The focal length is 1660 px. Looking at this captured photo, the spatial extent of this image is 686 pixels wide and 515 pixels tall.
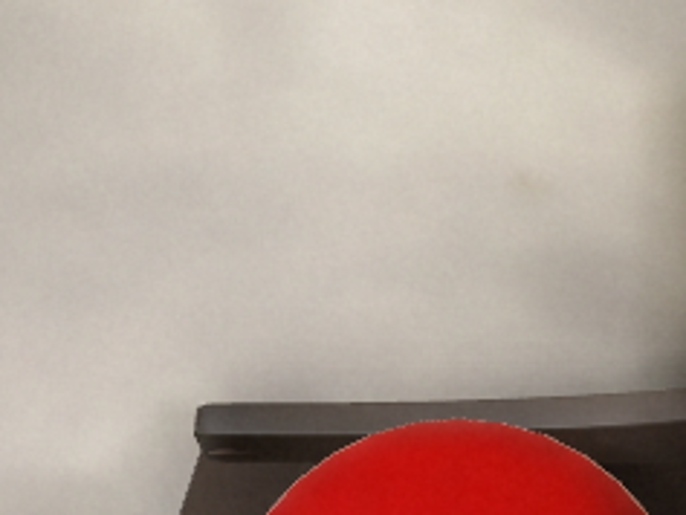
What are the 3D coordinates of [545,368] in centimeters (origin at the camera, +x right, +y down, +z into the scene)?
(1.8, 1.0, 14.5)

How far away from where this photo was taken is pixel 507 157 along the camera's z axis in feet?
0.49

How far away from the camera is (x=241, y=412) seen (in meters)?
0.14

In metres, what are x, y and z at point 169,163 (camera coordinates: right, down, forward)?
(-0.016, -0.009, 0.152)

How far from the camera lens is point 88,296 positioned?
0.494 ft

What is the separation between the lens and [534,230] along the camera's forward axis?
14.8 centimetres

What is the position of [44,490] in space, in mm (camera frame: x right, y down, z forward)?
(-26, 20, 147)

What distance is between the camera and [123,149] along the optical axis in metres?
0.15

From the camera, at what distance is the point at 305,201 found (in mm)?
150

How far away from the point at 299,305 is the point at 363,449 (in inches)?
1.63

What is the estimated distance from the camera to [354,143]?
0.495 ft

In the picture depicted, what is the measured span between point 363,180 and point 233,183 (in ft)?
0.04

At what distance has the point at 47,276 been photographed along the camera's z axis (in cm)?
15.1

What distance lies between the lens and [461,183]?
149mm
